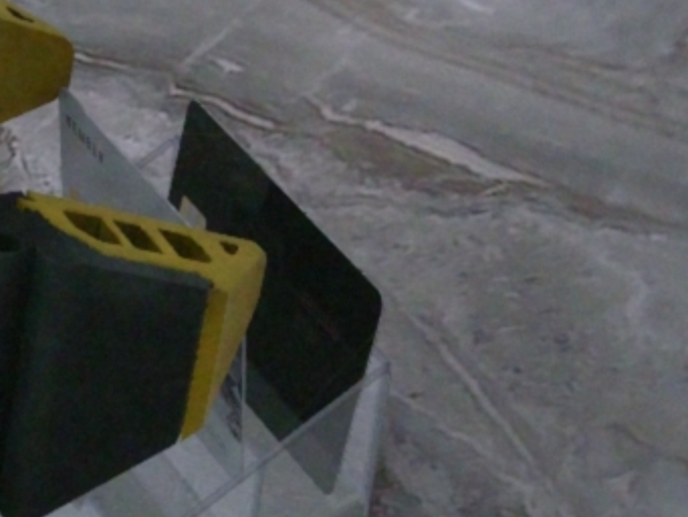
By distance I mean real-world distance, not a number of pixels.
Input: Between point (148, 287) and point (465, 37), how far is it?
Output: Approx. 0.269 m.
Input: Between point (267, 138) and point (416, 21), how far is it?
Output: Approx. 0.058 m.
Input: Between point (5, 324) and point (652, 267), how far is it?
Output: Approx. 0.230 m.
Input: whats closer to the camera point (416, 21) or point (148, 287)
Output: Point (148, 287).
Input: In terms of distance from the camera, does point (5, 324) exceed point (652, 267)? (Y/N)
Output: N.
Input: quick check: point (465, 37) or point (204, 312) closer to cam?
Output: Point (204, 312).
